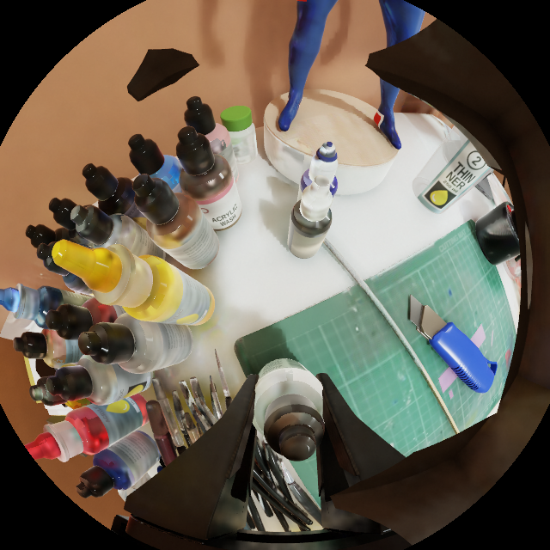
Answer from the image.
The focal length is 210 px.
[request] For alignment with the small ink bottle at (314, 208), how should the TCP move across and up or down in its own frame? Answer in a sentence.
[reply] The alignment correction needed for the small ink bottle at (314, 208) in the end effector's frame is 12 millimetres to the right and 76 millimetres up.
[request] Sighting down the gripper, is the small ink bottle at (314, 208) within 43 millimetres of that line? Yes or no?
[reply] no
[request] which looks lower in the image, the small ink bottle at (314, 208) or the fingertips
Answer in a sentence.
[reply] The fingertips are lower in the image.
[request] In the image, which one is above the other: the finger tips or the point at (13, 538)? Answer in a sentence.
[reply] The finger tips appear above the point at (13, 538) in the image.
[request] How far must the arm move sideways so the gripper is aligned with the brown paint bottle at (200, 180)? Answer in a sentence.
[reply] The lateral shift required before the jaws line up with the brown paint bottle at (200, 180) is 51 millimetres to the left.
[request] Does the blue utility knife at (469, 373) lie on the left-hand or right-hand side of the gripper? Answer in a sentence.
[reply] To line up with the blue utility knife at (469, 373), the gripper must shift right.
